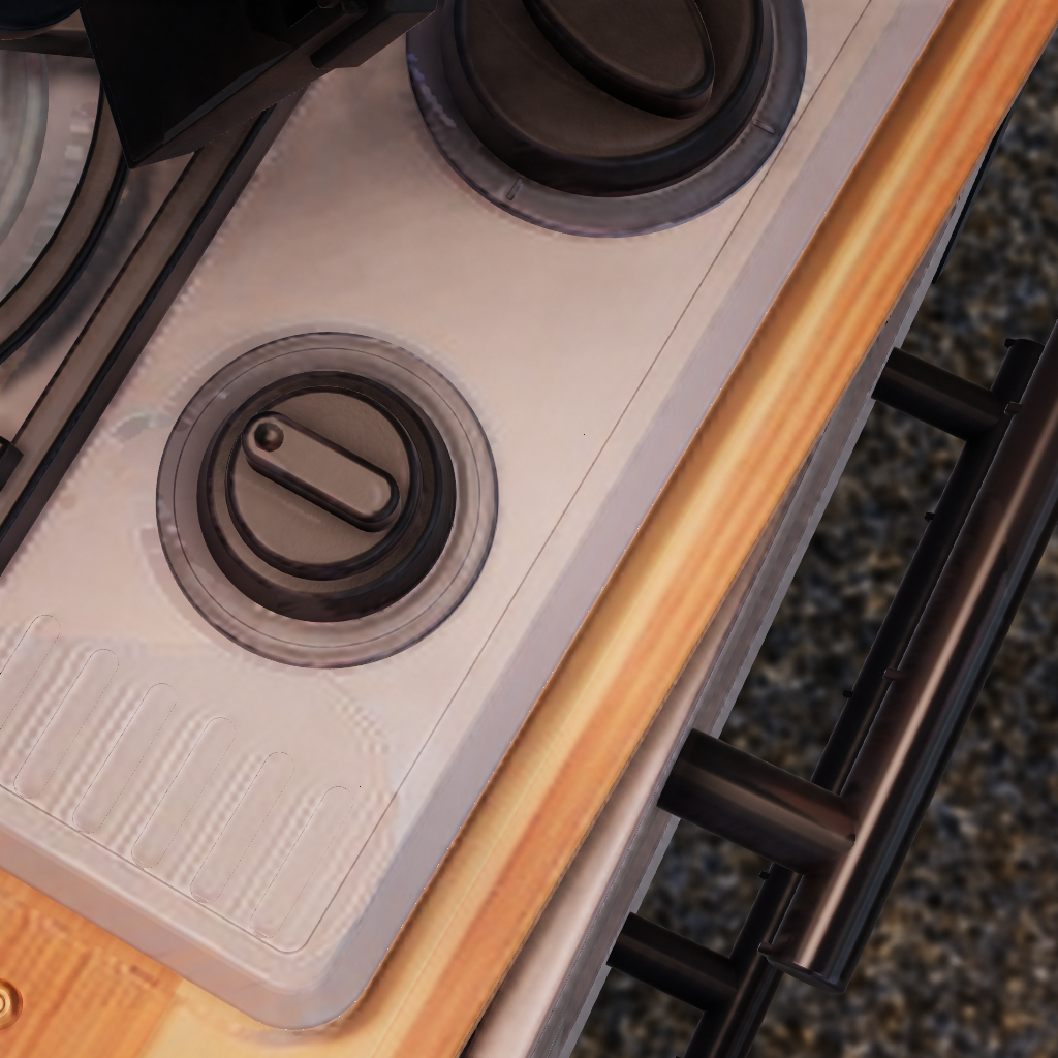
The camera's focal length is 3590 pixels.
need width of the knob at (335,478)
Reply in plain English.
Width-wise, the knob at (335,478) comes in at 1.4 inches.
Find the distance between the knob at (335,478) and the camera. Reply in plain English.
The estimated depth of the knob at (335,478) from the camera is 19.4 inches.
